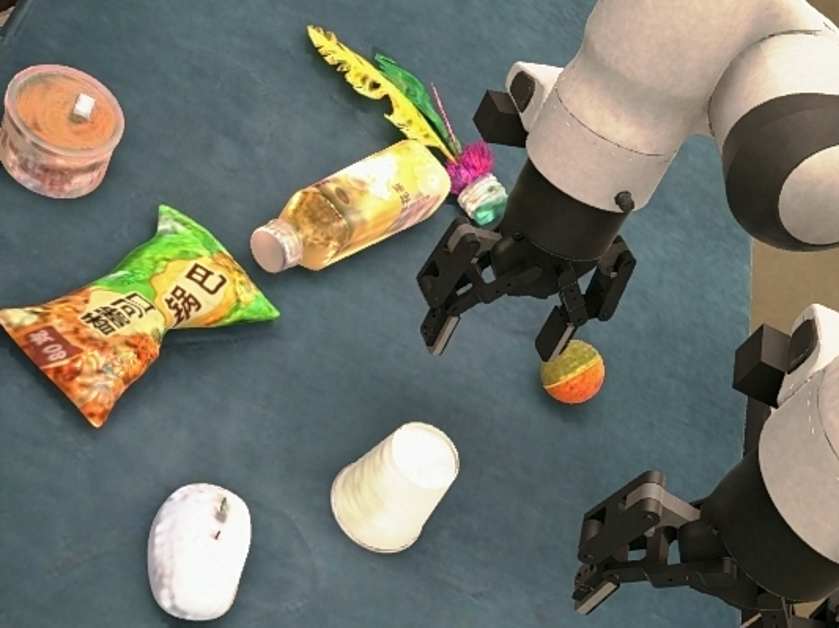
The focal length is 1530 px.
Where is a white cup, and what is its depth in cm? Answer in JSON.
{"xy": [378, 491], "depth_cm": 107.8}
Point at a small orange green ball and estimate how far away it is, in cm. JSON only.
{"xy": [569, 372], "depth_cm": 125.0}
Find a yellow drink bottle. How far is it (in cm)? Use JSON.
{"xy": [320, 222], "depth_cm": 119.1}
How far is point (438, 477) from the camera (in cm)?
107.9
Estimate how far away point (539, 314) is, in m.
1.33
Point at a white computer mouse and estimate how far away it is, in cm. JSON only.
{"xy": [206, 542], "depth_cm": 100.6}
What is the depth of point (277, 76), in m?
1.34
